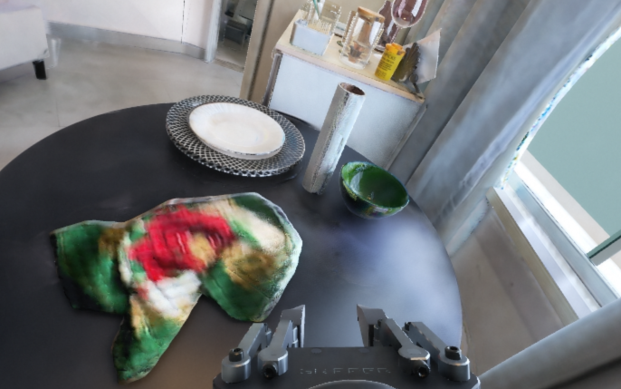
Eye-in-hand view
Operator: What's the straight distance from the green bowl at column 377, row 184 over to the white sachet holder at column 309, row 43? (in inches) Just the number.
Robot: 14.2
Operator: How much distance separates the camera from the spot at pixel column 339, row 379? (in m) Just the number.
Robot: 0.108
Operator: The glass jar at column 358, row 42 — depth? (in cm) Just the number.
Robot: 69.2
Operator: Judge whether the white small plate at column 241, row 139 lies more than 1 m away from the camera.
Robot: no
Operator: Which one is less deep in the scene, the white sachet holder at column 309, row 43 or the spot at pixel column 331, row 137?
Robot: spot at pixel column 331, row 137
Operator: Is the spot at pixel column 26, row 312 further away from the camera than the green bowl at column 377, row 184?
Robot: no
